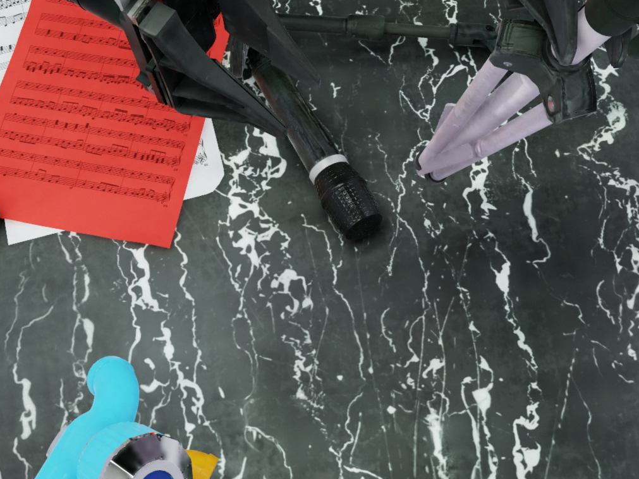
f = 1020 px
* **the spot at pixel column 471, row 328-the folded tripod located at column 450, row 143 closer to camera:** the folded tripod located at column 450, row 143
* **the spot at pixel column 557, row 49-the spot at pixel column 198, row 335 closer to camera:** the spot at pixel column 557, row 49
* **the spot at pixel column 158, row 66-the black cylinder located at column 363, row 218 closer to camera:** the spot at pixel column 158, row 66
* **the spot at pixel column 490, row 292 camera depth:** 91 cm
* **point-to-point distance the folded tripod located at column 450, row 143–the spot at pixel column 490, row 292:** 21 cm
